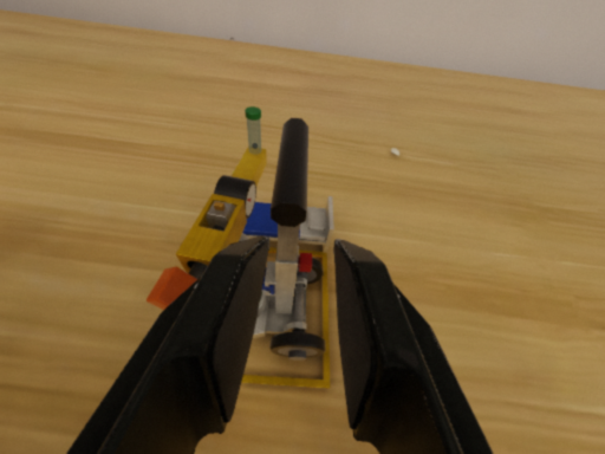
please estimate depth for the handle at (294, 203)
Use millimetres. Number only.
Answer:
82
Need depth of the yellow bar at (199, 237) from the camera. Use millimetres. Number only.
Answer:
117
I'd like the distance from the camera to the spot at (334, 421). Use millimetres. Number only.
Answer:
196
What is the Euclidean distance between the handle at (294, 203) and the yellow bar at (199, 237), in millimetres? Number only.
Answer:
61
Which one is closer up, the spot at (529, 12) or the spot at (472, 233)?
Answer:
spot at (472, 233)
